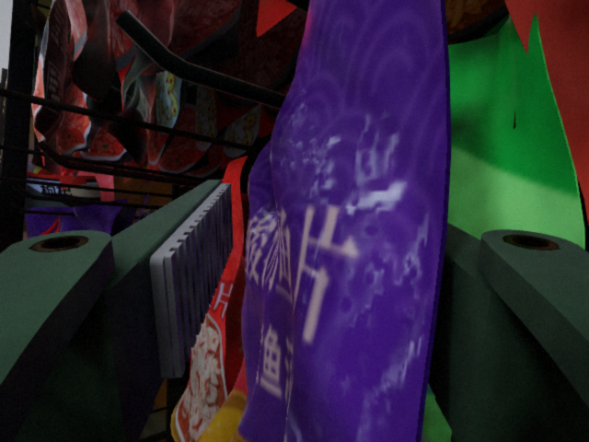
How far should I advance the hand so its fingertips are level with pixel 258,72, in centimetres? Round it. Answer: About 19 centimeters.
How far should I advance the hand so its fingertips are level with pixel 226,15, in centimetres? Round it. Answer: About 15 centimeters.
How far should I advance the hand so its fingertips are level with pixel 225,63, in centimetres? Round it. Answer: About 22 centimeters.
Find how much pixel 226,15 is above or below the end effector axis, per the wrist camera. In centimetres, please. Round it. Answer: 10 centimeters up.
The gripper should point straight at pixel 258,72. How far must it move in each in-plane direction, in centimetres? Round it. Answer: 2 centimeters to the left, 7 centimeters up.
